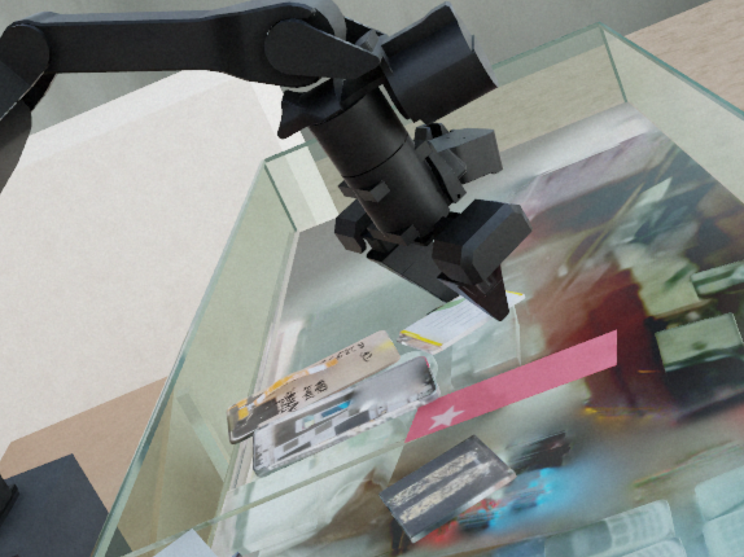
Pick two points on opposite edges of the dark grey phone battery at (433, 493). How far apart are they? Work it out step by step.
True size ≈ 7.5 cm
Edge pixels: (395, 518), (495, 454)
Size in the image = √((495 - 395)² + (518 - 454)²) = 119 px
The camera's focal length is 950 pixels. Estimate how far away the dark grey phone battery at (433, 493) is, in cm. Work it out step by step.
Distance from the camera = focal length × true size / size in the image = 950 × 7.5 / 119 = 59.9 cm
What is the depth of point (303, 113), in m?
0.646
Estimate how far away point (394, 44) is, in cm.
63.7
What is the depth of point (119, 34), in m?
0.638
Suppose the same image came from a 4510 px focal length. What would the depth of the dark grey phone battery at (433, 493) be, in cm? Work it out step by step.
Distance from the camera = focal length × true size / size in the image = 4510 × 7.5 / 119 = 284.2 cm
